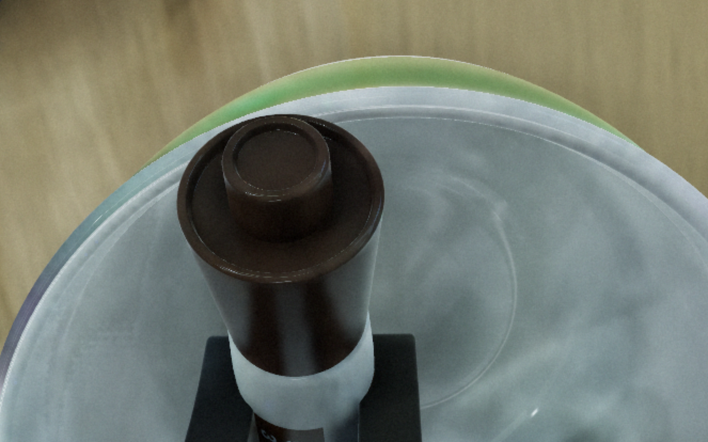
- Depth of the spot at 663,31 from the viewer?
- I'd say 8.1 inches.
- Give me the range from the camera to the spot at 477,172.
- About 8.1 inches from the camera.
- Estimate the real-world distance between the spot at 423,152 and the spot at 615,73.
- Estimated: 1.8 inches.
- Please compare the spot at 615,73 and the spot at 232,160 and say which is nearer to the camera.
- The closer one is the spot at 232,160.
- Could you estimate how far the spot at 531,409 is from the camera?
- 8.6 inches or so.
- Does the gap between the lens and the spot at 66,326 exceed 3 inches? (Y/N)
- Y
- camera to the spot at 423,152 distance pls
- Estimated at 8.1 inches.
